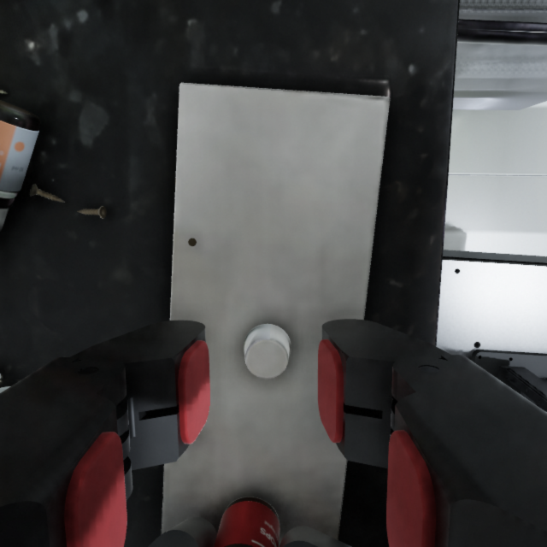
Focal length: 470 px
(1) Along the viewing direction, how far away is the spot at pixel (320, 453) (centimetres)?
Solution: ~25.2 centimeters
(2) in the picture how much farther away the spot at pixel (343, 473) is than the spot at pixel (92, 389)
Measure in centimetres.
Solution: ~12.6 centimeters
(3) Give the 3D distance separating the white bottle cap at (261, 351) and the spot at pixel (91, 478). Measure in centimetres.
Solution: ~12.8 centimeters
